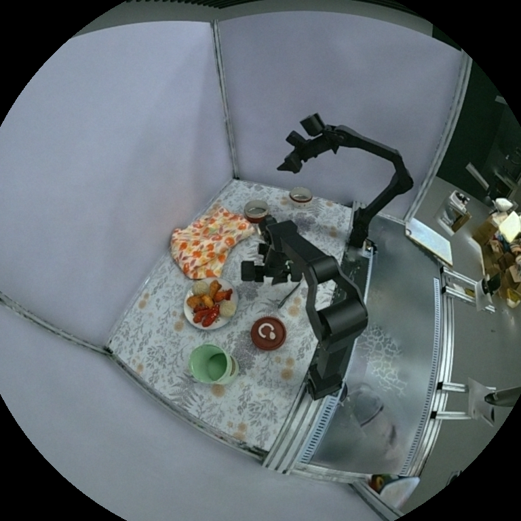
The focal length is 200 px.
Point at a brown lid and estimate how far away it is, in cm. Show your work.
Location: (267, 329)
Endpoints: (251, 333), (286, 333)
Size in the image = 286 - 251 = 35 px
True size ≈ 11.2 cm
Distance = focal length · true size / size in the image = 200 · 11.2 / 35 = 64.0 cm
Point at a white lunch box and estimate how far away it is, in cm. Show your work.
Location: (296, 195)
Endpoints: (289, 198), (312, 198)
Size in the image = 312 - 289 = 23 px
True size ≈ 11.4 cm
Distance = focal length · true size / size in the image = 200 · 11.4 / 23 = 99.1 cm
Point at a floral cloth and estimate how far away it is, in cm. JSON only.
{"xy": [207, 235], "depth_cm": 84.8}
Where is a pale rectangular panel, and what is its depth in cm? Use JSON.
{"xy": [422, 239], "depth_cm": 79.9}
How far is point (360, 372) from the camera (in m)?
0.53
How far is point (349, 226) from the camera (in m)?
0.90
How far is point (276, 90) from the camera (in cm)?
69.1
